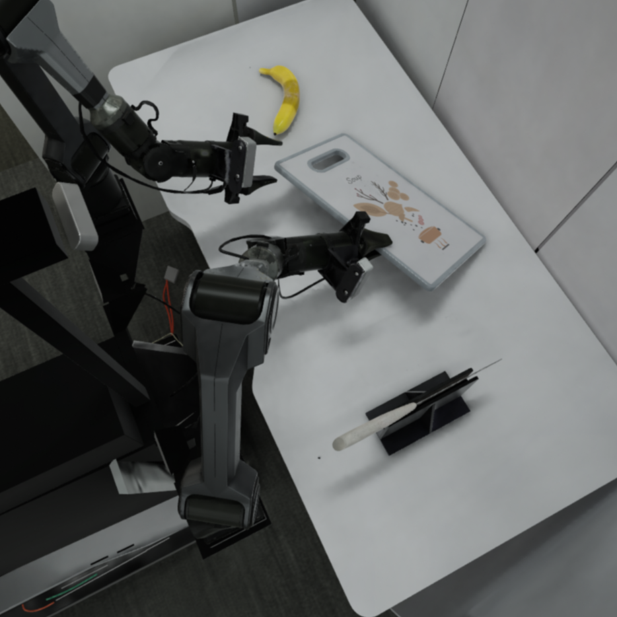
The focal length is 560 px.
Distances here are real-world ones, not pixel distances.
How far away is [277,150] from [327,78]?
217 mm

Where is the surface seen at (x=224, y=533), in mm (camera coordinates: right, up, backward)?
(-124, -334, -831)

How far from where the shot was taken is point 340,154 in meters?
1.104

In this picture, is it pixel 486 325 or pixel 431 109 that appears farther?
pixel 431 109

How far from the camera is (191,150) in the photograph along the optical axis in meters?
0.854

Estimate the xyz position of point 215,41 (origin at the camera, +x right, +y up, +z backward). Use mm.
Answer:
(-210, 599, -1259)

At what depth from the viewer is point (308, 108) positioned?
1.187 metres

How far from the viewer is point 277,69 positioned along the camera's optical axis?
118.8cm

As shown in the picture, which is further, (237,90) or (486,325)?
(237,90)

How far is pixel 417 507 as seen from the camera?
0.886m

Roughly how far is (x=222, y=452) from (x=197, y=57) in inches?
37.26

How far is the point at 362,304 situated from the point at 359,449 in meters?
0.258

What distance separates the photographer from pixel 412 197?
3.515ft

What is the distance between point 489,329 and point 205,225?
566 mm

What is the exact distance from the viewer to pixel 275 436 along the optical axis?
0.929 m

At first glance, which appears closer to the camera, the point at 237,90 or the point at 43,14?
the point at 43,14

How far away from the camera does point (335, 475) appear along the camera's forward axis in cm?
90.5
